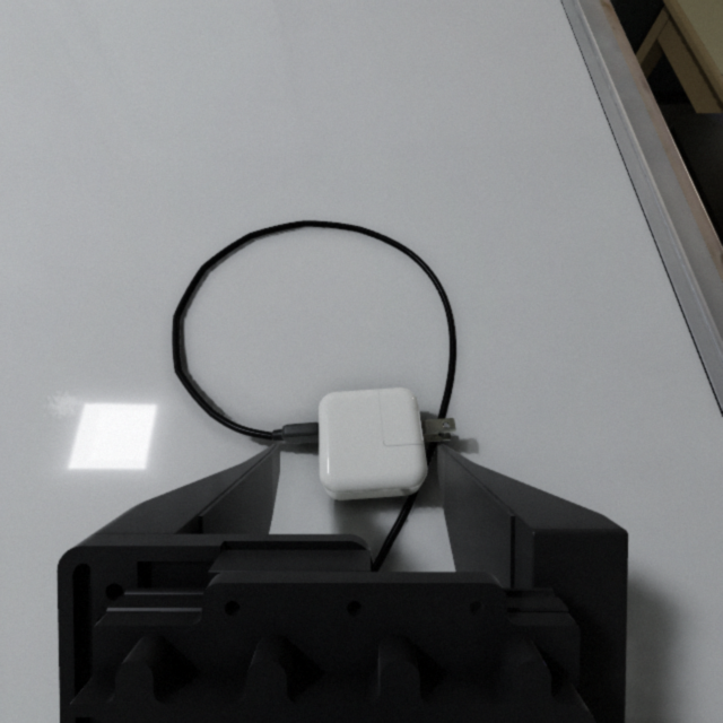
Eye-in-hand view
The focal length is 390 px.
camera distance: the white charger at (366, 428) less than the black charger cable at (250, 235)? yes
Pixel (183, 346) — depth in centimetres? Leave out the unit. 21.8
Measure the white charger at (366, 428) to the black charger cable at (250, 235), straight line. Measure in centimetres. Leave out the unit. 15.0
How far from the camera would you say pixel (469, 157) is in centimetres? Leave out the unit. 27.4
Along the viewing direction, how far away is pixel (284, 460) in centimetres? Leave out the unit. 19.2
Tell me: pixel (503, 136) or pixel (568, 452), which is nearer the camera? pixel (568, 452)
